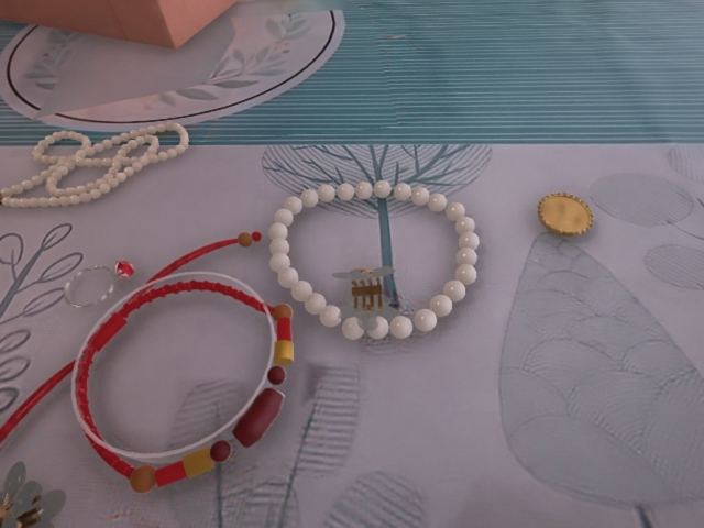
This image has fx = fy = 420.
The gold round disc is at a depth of 6.2 inches.
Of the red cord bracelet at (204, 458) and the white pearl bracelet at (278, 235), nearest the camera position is the red cord bracelet.
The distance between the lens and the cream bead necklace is 7.5 inches.
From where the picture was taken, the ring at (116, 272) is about 5.8 inches away.
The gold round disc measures 0.8 inches across.
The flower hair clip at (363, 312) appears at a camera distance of 5.3 inches.
